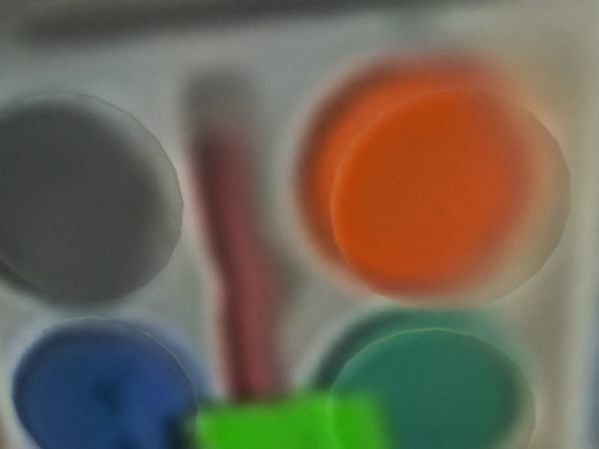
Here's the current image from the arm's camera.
Query: Checking: how far is the surface at 560,208 from my camera right now (millimeters)? Answer in JSON.
Result: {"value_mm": 57}
Query: For this image, determine the depth of the surface at 85,237. [millimeters] Answer in JSON.
Result: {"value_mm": 61}
Query: What's the distance to the surface at 220,427 from the camera position (millimeters)? Answer in JSON.
Result: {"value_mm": 70}
Query: Find the distance between the surface at 268,417 and the camera. [millimeters] Answer in JSON.
Result: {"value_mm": 69}
Query: What's the depth to the surface at 530,298 (millimeters)? Answer in JSON.
Result: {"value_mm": 62}
Query: How far into the scene is the surface at 501,435, counting from the camera (millimeters)? Answer in JSON.
Result: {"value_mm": 66}
Query: What's the z-distance of the surface at 448,135 from the camera (millimeters)? Answer in JSON.
Result: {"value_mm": 55}
